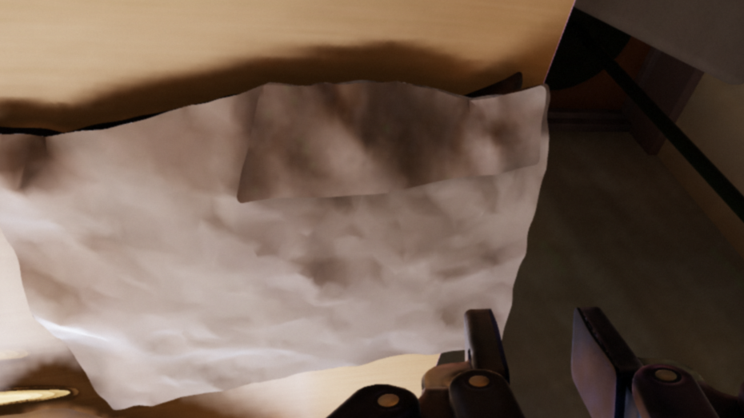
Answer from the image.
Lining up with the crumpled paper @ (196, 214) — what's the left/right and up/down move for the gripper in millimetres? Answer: 94 mm left, then 32 mm up
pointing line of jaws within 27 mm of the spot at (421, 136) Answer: No
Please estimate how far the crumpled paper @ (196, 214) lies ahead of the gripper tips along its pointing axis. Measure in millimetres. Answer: ~12 mm
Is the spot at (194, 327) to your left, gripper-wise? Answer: Yes
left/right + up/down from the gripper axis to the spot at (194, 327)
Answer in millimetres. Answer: 105 mm left, then 11 mm down
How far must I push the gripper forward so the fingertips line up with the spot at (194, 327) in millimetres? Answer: ~31 mm
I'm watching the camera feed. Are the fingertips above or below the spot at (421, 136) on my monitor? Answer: Below
